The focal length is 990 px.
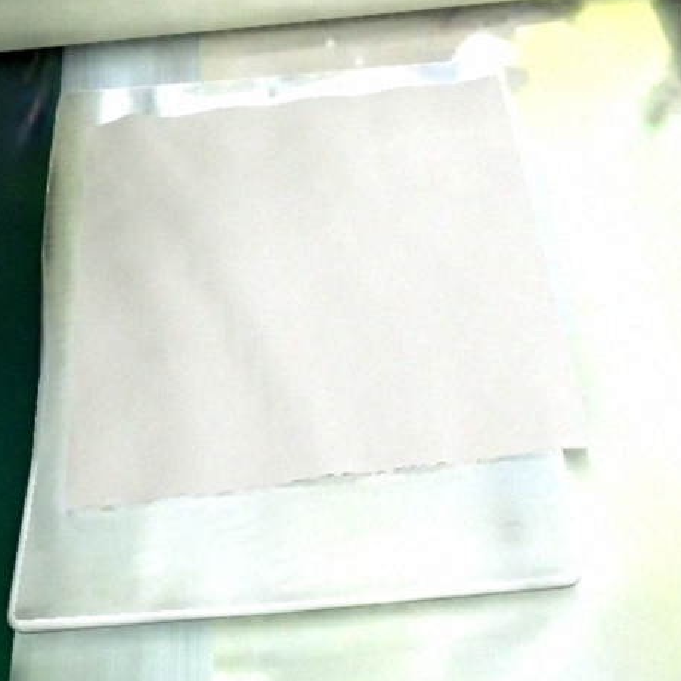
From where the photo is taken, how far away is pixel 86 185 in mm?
230

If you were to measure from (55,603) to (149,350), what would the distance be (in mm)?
53

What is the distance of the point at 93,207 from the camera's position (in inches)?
8.91

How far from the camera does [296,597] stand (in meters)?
0.174

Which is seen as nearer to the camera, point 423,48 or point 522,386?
point 522,386

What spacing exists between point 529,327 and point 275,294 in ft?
0.174

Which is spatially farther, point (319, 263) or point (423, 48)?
point (423, 48)

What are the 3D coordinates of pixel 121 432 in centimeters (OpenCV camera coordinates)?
(-4.3, 1.8, 19.4)

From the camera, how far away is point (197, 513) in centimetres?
18.5

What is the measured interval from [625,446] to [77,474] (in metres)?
0.105

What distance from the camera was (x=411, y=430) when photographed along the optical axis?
0.619 feet

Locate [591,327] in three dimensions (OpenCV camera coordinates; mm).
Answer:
(52, -3, 205)

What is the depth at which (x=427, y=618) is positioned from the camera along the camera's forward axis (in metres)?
0.175

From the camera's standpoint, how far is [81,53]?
0.262 metres

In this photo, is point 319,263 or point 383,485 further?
point 319,263

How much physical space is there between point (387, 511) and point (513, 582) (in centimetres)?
2.6

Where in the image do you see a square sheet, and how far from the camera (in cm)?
(390, 214), 21.9 cm

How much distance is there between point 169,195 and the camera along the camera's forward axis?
0.225 m
